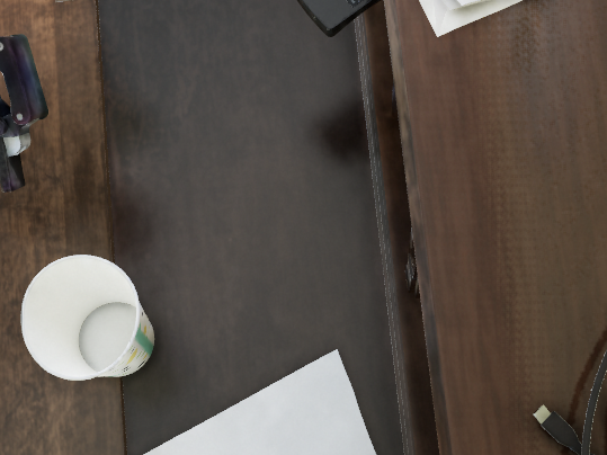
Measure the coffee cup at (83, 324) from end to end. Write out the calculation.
Physical span ≈ 9.2 cm
Opposite edges: (55, 261), (107, 376)
Span in the image = sqrt((107 - 55)^2 + (376 - 261)^2) = 126 px
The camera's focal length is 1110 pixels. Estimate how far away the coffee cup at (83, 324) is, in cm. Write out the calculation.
Depth = focal length * physical span / span in the image = 1110 * 9.2 / 126 = 81.0 cm
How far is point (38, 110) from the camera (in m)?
0.753
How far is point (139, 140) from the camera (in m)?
0.942
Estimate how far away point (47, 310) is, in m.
0.837
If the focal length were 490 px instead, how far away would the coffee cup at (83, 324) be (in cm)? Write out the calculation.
Depth = focal length * physical span / span in the image = 490 * 9.2 / 126 = 35.8 cm
